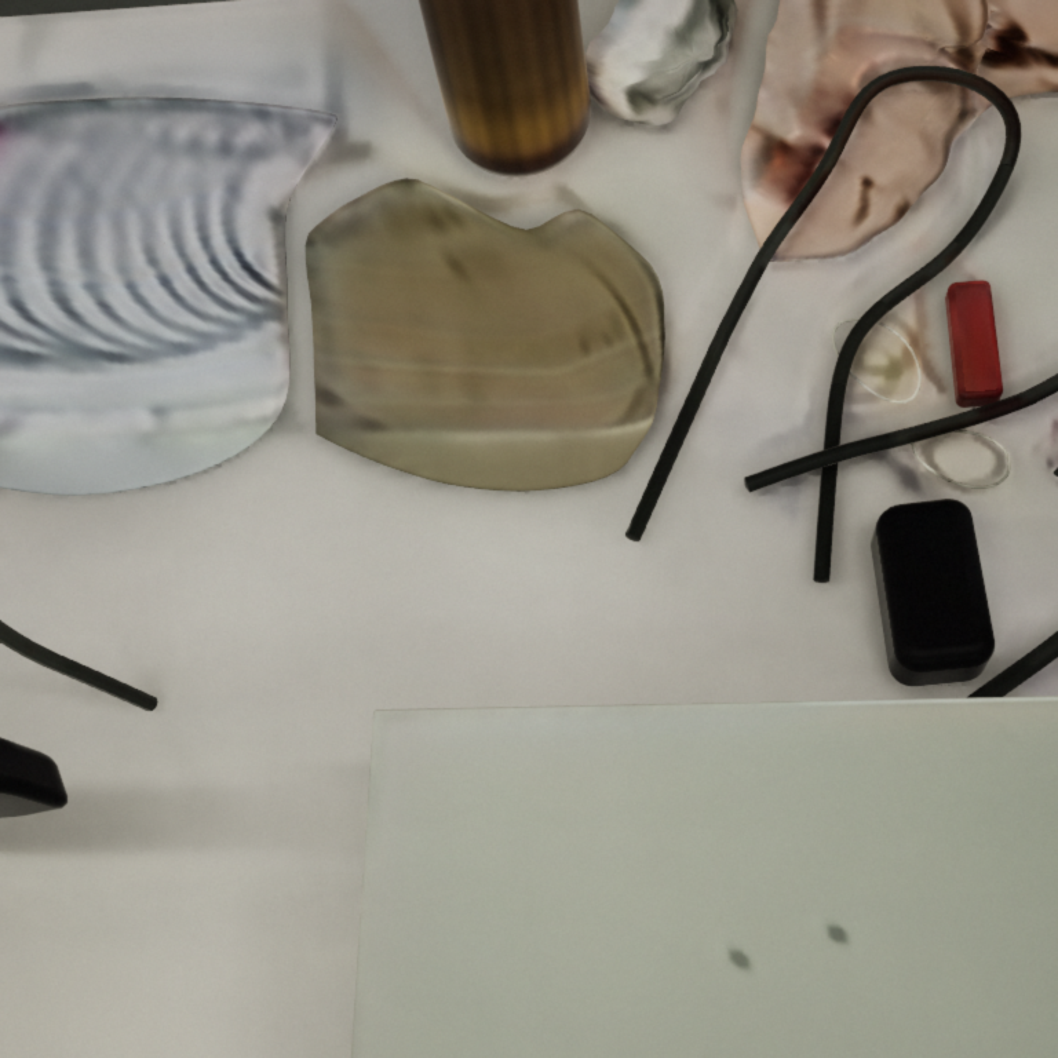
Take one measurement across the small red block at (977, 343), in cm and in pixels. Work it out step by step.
Real span ≈ 2.1 cm
Edges: (950, 346), (997, 341)
Span in the image = √((997 − 950)² + (346 − 341)²) = 47 px
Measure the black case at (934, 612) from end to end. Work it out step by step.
Real span ≈ 7.7 cm
Edges: (919, 501), (945, 684)
Span in the image = √((945 − 919)² + (684 − 501)²) = 185 px
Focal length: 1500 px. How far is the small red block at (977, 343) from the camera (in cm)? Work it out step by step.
Depth = focal length × real span / span in the image = 1500 × 2.1 / 47 = 67.0 cm
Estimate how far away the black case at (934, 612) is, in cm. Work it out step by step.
Depth = focal length × real span / span in the image = 1500 × 7.7 / 185 = 62.4 cm
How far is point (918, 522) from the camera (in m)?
0.620
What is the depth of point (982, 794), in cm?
47.1
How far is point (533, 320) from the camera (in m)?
0.690
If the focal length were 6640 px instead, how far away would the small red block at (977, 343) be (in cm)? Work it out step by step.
Depth = focal length × real span / span in the image = 6640 × 2.1 / 47 = 296.7 cm
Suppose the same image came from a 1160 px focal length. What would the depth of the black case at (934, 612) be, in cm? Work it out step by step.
Depth = focal length × real span / span in the image = 1160 × 7.7 / 185 = 48.3 cm
